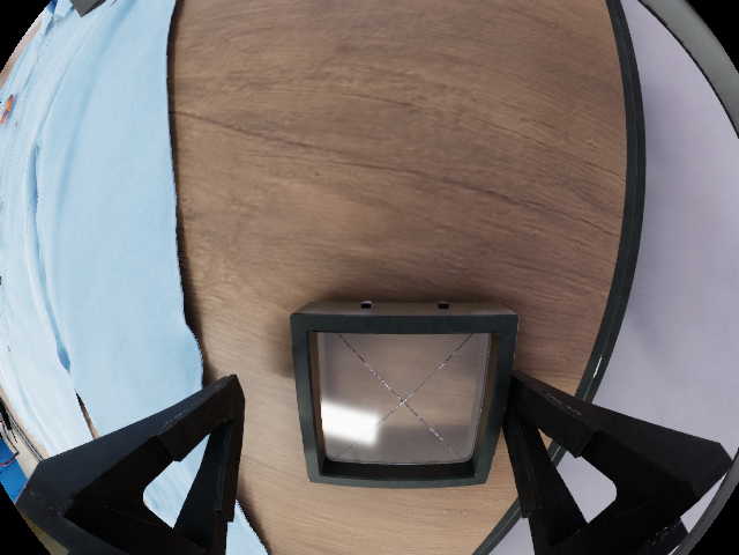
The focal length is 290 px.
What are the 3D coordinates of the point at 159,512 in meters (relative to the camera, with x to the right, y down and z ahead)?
(-0.158, 0.177, 0.126)

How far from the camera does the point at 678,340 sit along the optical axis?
0.290ft

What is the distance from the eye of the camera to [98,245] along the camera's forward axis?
0.359ft

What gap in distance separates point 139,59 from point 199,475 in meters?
0.203

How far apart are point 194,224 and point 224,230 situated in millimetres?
16

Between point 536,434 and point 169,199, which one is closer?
point 536,434

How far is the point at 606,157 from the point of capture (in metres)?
0.089

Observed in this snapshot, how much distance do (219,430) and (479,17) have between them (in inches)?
7.65

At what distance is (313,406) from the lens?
89mm

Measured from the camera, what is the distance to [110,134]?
3.98 inches

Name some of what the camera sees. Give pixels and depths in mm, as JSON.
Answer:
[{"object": "small black box", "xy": [389, 386], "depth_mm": 94}]

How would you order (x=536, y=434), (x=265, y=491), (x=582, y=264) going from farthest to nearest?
(x=265, y=491), (x=582, y=264), (x=536, y=434)

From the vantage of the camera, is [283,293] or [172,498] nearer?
[283,293]

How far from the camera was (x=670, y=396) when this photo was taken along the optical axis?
0.274ft

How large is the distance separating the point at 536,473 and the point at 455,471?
0.035 meters

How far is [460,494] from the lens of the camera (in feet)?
0.364

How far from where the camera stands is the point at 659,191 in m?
0.113

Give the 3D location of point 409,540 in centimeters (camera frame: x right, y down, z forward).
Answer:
(2.3, 15.1, 11.8)
